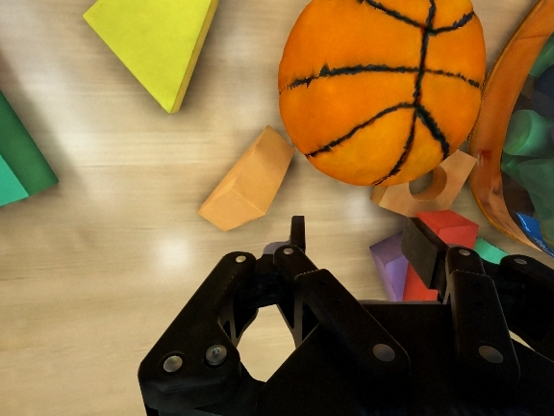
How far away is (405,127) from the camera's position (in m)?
0.156

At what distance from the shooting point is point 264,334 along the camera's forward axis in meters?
0.340

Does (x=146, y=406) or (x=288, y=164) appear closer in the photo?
(x=146, y=406)

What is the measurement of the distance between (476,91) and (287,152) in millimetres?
144

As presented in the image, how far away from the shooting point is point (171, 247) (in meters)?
0.287

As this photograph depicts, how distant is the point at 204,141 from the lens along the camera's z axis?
25.5 centimetres

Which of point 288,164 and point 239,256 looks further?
point 288,164

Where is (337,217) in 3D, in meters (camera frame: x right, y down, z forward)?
(0.063, 0.009, 0.297)

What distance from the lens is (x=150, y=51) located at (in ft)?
0.656

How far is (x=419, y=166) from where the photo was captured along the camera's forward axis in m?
0.178

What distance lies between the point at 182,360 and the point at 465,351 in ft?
0.221

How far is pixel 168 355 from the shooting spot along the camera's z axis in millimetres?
72

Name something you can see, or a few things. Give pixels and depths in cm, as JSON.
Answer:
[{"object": "orange ball", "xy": [404, 57], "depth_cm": 14.7}, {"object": "orange triangle block", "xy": [224, 206], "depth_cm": 24.2}]

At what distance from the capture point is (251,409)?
0.068 metres

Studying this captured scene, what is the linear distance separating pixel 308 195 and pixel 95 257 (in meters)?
0.209

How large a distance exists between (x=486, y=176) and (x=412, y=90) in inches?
7.27

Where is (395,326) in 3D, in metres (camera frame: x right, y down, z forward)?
(0.034, 0.034, 0.081)

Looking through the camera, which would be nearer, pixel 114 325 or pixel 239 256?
pixel 239 256
